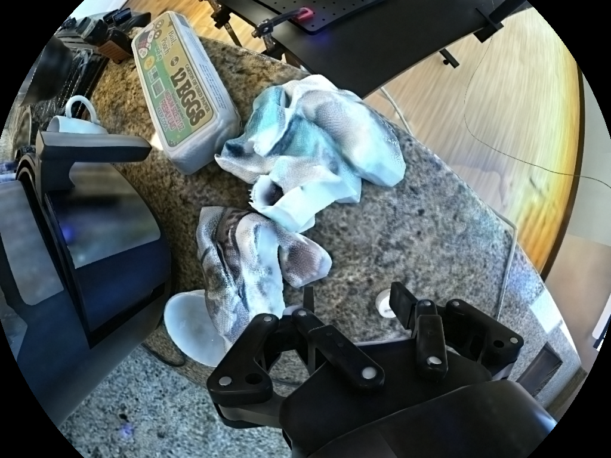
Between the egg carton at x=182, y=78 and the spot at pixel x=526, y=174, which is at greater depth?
the spot at pixel x=526, y=174

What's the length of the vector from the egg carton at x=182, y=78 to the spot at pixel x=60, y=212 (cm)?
About 20.2cm apart.

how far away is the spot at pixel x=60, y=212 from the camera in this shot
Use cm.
That's 10.4cm.

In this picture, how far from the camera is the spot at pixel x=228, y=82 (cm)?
Roughly 25.4cm from the viewpoint.

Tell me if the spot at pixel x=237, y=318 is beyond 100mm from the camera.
Yep.

